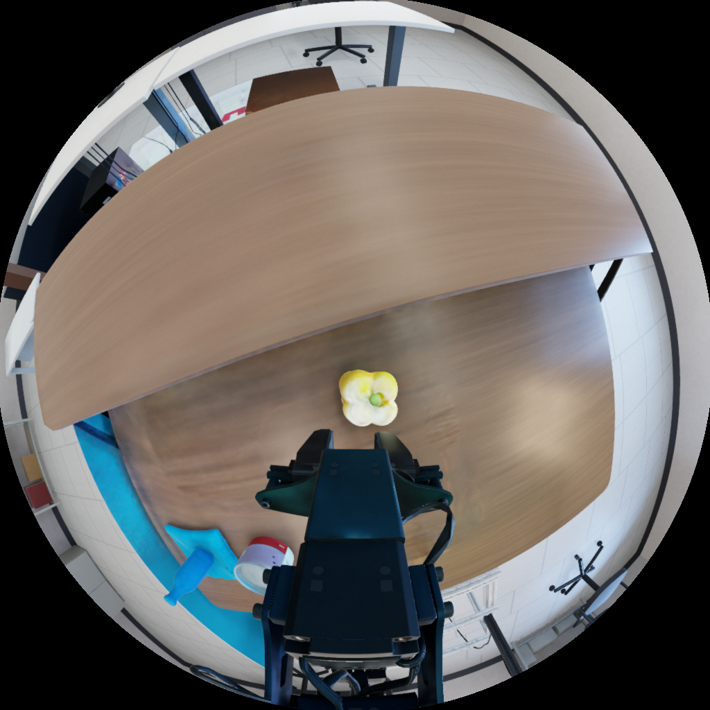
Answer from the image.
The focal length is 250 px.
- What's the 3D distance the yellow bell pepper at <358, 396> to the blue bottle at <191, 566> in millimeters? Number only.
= 326
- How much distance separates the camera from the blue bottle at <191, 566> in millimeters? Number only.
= 187
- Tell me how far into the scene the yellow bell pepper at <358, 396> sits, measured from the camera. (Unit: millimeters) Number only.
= 200
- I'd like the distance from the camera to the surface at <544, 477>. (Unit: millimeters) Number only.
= 245
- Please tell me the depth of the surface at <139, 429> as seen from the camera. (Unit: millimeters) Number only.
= 245
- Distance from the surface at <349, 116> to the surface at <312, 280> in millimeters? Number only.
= 139
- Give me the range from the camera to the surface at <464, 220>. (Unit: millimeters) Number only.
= 120
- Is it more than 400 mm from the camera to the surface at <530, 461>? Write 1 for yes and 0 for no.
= 0
